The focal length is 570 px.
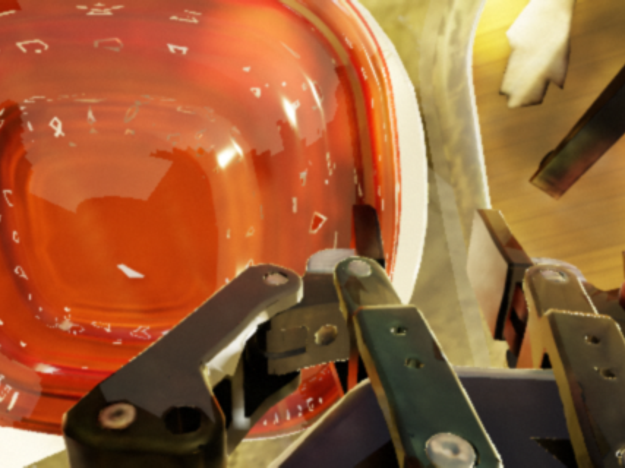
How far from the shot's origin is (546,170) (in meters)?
1.082

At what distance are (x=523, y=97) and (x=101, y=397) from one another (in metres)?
1.171

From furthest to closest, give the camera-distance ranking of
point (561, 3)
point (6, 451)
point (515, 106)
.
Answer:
point (515, 106), point (561, 3), point (6, 451)

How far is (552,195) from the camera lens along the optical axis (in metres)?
1.107

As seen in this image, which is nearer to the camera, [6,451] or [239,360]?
[239,360]

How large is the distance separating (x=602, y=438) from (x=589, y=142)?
1088 mm

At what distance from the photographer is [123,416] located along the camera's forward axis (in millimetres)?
81

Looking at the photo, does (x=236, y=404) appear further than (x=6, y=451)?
No

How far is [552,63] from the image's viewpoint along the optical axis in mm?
1099

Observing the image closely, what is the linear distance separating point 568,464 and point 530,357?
0.036 meters

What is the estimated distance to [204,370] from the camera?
93 mm

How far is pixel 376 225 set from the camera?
5.86 inches

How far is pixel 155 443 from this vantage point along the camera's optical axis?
77 mm

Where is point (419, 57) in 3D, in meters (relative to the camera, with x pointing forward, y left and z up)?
(0.232, -0.043, 0.071)

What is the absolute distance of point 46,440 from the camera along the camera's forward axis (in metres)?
0.326

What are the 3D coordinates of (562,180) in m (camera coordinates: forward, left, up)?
(1.088, -0.470, 0.100)

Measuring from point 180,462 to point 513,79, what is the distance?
116.1 cm

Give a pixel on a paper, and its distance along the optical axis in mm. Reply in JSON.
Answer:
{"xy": [521, 82], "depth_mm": 1117}
